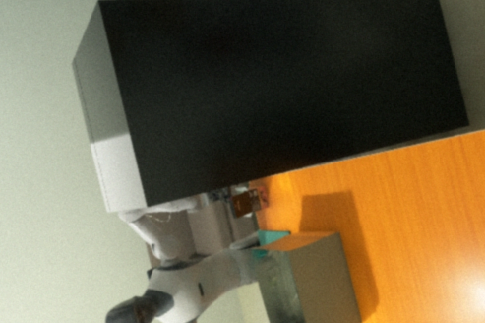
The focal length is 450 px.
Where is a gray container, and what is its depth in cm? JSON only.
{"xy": [310, 309], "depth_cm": 177.3}
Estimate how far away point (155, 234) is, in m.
2.27
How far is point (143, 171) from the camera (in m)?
1.37
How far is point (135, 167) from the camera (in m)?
1.39
